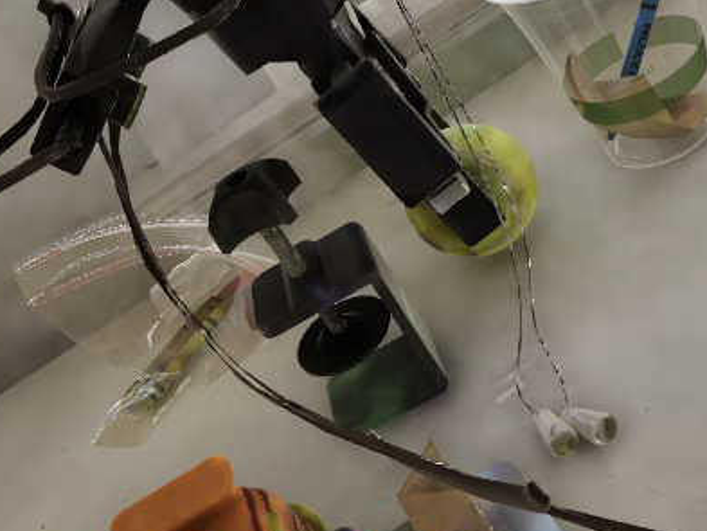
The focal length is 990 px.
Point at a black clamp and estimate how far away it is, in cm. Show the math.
Pixel: (344, 335)
Edges: (239, 168), (399, 415)
Size in pixels = √((399 − 239)² + (415 − 168)²) = 294 px
Actual size ≈ 12.5 cm
Depth = focal length × actual size / size in pixels = 990 × 12.5 / 294 = 42.1 cm
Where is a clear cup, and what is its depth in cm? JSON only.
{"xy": [589, 22], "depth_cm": 40.7}
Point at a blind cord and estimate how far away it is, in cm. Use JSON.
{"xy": [607, 425], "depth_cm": 35.6}
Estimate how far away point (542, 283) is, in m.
0.442
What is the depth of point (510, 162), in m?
0.443
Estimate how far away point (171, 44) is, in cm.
32.1
